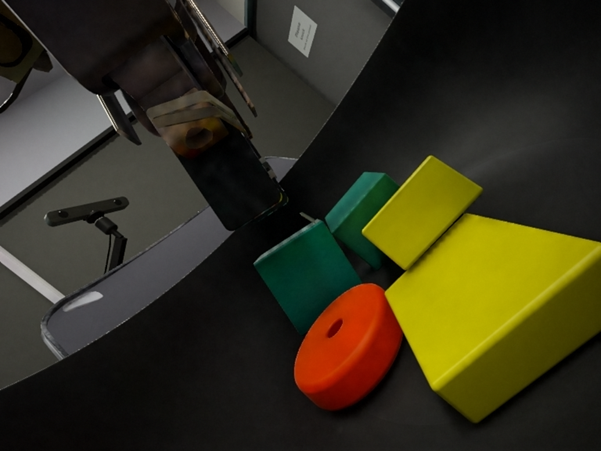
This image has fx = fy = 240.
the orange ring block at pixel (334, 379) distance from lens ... 5.5cm
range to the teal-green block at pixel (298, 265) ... 9.1cm
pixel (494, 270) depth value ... 4.0cm
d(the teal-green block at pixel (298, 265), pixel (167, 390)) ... 5.4cm
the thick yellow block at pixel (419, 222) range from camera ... 6.1cm
